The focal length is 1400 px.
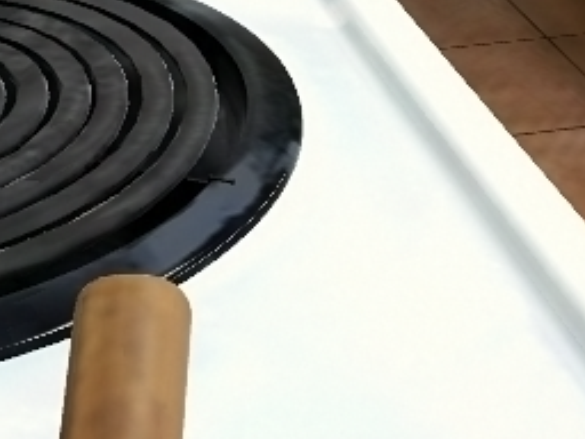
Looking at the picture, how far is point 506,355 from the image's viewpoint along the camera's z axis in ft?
0.984

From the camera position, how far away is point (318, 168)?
370 mm

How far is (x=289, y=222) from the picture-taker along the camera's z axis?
1.137ft

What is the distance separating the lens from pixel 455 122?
0.380 meters

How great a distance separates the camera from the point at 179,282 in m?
0.322

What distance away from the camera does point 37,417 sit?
28.1cm

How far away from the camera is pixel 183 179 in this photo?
1.168 feet

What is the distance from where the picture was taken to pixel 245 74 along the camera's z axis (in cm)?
40.6
